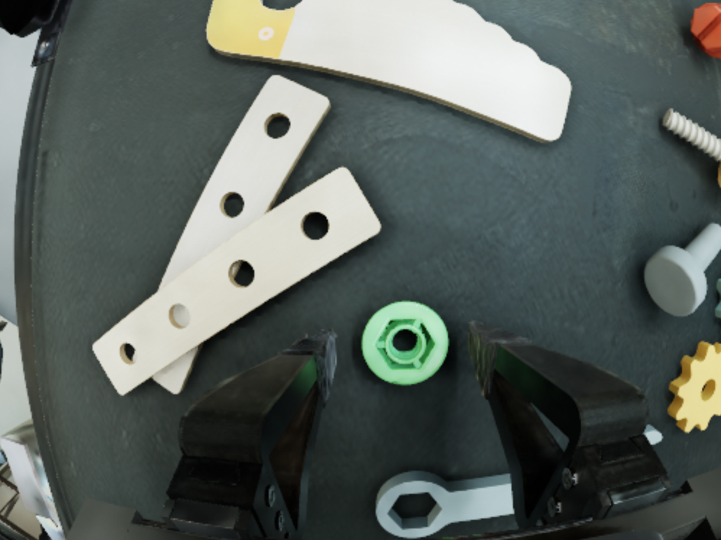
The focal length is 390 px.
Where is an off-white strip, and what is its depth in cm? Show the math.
Pixel: (268, 234)
Edges: (213, 249), (251, 310)
Span in the image = √((251 - 213)² + (310 - 249)²) = 72 px
Physical span ≈ 3.0 cm
Distance = focal length × physical span / span in the image = 390 × 3.0 / 72 = 16.2 cm
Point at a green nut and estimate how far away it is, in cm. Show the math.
Pixel: (408, 373)
Edges: (361, 343), (447, 343)
Span in the image = 447 - 361 = 86 px
Physical span ≈ 3.4 cm
Distance = focal length × physical span / span in the image = 390 × 3.4 / 86 = 15.4 cm
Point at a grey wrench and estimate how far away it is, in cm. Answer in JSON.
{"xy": [457, 506], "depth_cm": 16.9}
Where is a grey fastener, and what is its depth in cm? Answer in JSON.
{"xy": [669, 283], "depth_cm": 13.5}
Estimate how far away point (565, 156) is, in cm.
14.7
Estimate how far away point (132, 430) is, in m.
0.183
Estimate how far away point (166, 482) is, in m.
0.188
